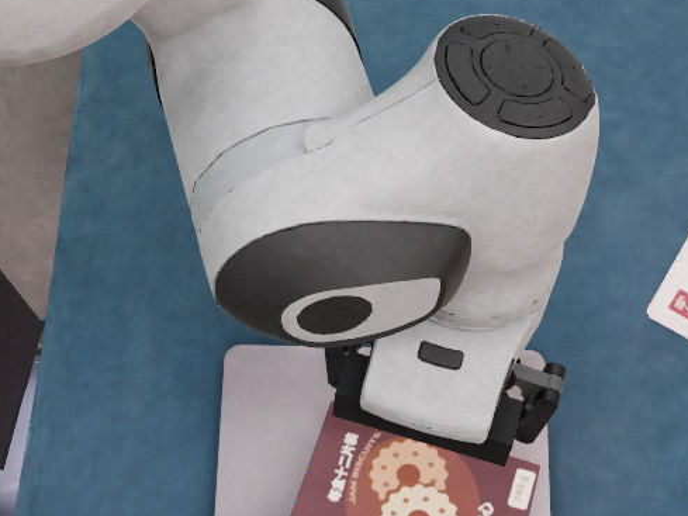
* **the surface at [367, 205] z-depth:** 529 mm
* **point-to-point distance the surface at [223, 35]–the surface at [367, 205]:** 109 mm
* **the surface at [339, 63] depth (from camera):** 578 mm
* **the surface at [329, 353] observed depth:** 750 mm
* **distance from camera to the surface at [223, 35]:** 573 mm
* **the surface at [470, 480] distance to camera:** 781 mm
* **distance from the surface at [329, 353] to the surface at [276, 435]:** 120 mm
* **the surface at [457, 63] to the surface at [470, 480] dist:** 333 mm
